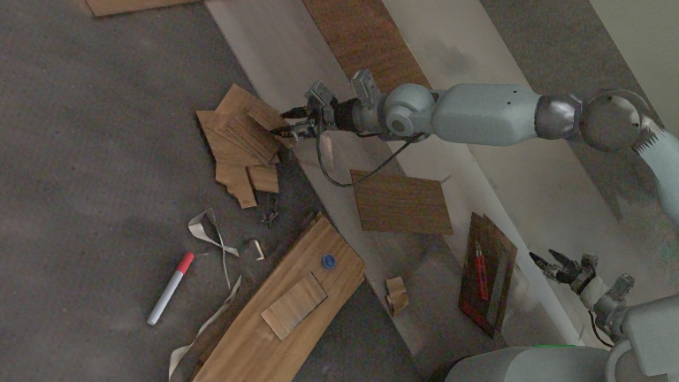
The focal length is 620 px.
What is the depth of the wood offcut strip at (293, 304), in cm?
120.2
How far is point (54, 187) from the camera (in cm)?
103.1
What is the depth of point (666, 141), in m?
0.91
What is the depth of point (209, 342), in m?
1.10
